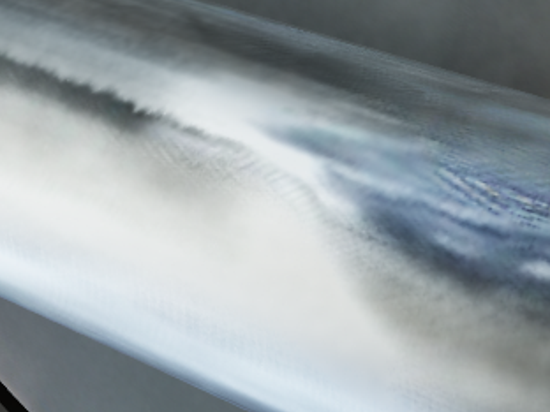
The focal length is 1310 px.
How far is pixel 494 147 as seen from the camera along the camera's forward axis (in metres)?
0.277

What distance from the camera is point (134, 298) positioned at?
31.9 centimetres

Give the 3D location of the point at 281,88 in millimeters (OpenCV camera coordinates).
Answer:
(2, -27, 307)

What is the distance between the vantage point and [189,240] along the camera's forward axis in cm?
30.3

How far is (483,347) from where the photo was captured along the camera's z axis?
0.259 metres

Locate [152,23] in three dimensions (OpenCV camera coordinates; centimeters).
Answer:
(-3.0, -4.6, 33.8)

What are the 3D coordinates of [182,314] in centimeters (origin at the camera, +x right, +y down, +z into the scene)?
(-2.1, 2.5, 31.0)

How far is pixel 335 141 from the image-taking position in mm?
291

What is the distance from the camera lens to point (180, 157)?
307mm

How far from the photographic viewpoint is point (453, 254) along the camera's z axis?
0.872 ft

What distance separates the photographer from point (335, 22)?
394mm

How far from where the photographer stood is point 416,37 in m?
0.378
